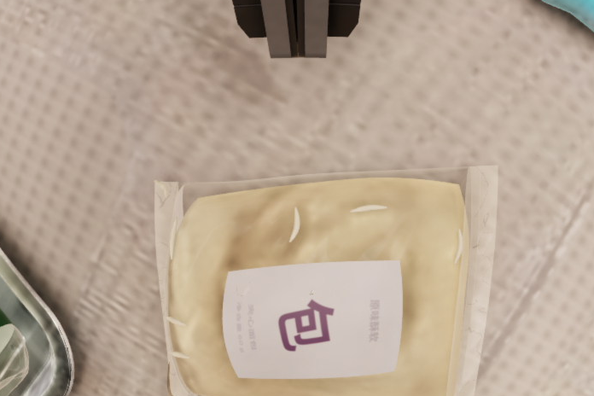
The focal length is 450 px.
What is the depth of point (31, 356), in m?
0.203
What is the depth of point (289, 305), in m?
0.152
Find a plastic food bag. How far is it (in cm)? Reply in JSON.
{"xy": [296, 302], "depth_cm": 15.2}
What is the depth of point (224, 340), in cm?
15.6
